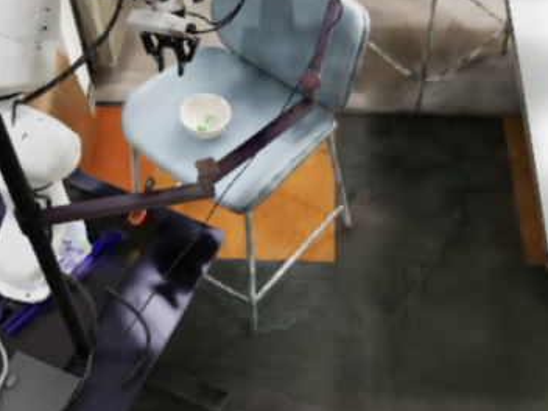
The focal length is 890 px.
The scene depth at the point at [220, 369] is 2.62 m.
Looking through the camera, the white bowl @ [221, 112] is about 2.35 m away.
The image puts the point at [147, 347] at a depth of 1.74 m.
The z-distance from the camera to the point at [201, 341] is 2.67 m.
